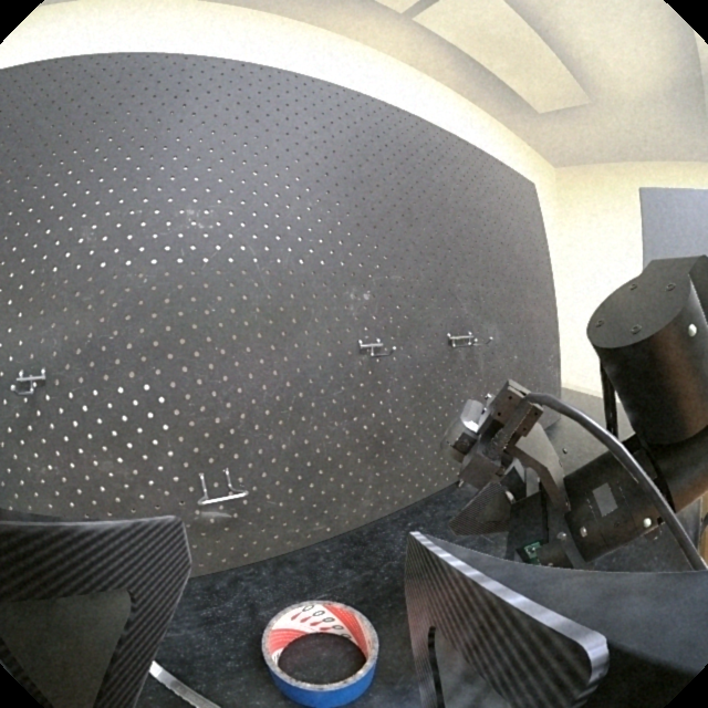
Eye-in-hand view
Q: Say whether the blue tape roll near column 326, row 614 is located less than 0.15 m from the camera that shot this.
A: no
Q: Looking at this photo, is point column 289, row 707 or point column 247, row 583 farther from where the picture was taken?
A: I'd go with point column 247, row 583.
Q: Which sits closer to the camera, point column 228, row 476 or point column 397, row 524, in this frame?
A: point column 228, row 476
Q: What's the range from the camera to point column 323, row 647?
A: 0.195 m, roughly.
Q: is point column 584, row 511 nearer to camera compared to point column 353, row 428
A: yes
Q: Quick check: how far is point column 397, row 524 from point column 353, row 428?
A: roughly 0.143 m
